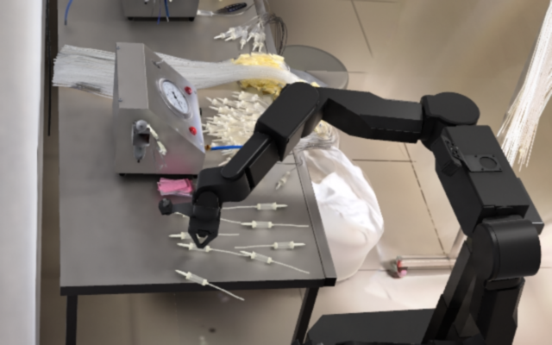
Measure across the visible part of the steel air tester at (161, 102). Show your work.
Physical span ≈ 29.8 cm
Endpoints: (160, 174), (163, 60)
Span in pixels = sqrt((163 - 160)^2 + (174 - 60)^2) = 114 px
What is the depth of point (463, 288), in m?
2.545
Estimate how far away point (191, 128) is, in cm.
245.4
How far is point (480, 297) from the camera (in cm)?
215.4
